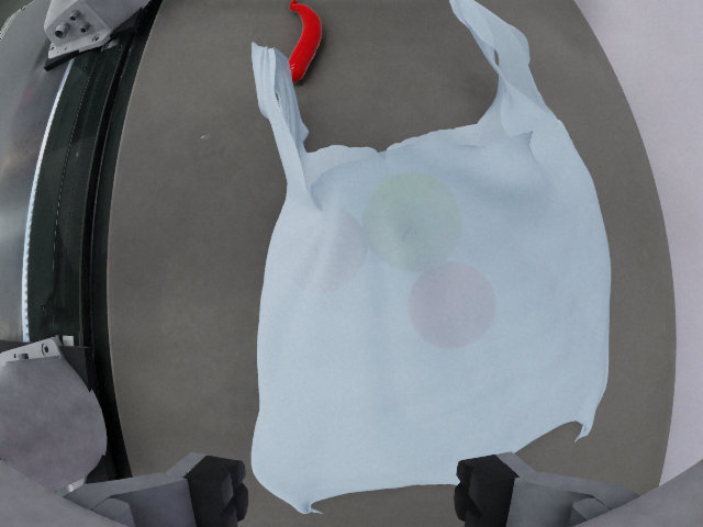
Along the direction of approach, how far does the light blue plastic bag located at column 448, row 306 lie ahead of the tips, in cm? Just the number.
9.2

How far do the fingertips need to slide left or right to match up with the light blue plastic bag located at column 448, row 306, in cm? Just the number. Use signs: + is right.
5.2

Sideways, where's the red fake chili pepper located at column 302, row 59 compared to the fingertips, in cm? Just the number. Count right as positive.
-5.2

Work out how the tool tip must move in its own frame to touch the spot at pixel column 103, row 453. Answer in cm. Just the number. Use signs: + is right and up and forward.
(-27.3, -12.6, 19.6)

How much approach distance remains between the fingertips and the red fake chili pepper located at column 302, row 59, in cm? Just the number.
19.3

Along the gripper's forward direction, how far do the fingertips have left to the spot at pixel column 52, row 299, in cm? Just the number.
20.5

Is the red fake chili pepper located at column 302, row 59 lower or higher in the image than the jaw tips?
higher

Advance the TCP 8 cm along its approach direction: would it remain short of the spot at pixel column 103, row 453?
yes

